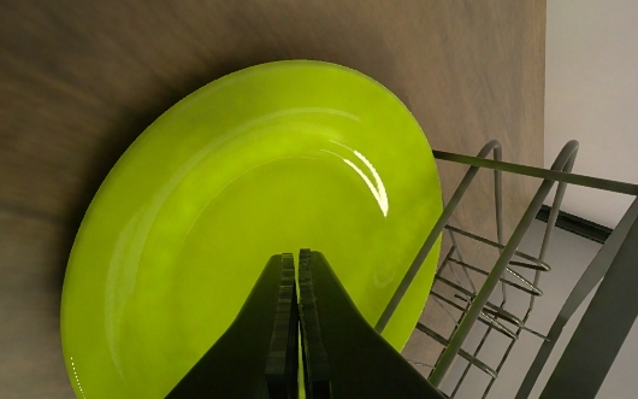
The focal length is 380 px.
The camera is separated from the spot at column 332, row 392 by 47 mm.
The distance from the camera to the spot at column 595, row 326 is 116 mm.
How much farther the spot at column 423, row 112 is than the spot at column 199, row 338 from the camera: 94 mm.
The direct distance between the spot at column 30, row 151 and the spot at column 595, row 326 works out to 157 mm.
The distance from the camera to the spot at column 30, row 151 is 84 mm.
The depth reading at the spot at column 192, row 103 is 99 mm.
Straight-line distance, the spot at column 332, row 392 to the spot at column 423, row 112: 203 mm.
